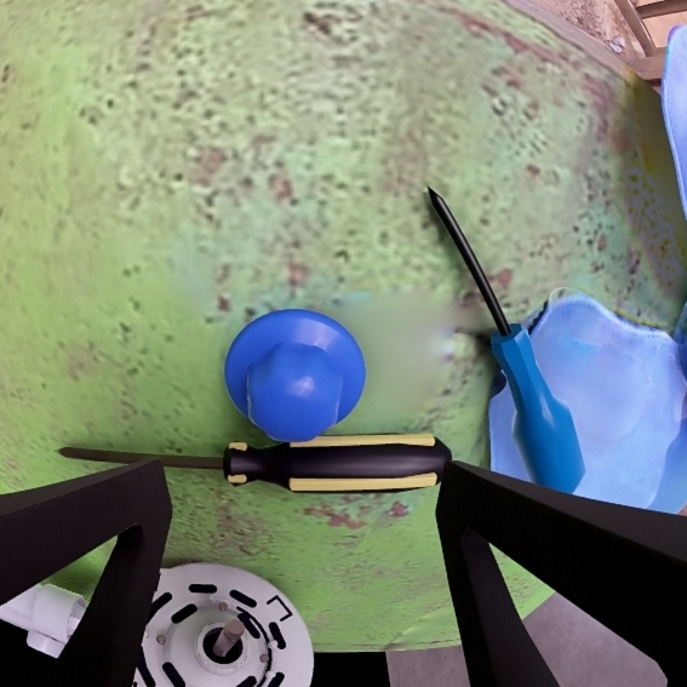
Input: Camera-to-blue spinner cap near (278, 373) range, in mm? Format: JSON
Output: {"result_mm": 119}
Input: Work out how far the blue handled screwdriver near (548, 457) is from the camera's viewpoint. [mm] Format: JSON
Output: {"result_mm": 137}
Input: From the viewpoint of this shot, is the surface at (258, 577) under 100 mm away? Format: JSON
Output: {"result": false}
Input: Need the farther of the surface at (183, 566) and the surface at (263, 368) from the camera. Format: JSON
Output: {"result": "surface at (183, 566)"}
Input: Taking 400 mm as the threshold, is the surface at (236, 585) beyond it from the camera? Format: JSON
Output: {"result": false}
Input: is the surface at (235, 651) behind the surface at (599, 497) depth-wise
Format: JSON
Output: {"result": false}
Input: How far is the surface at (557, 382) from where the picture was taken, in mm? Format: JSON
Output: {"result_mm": 155}
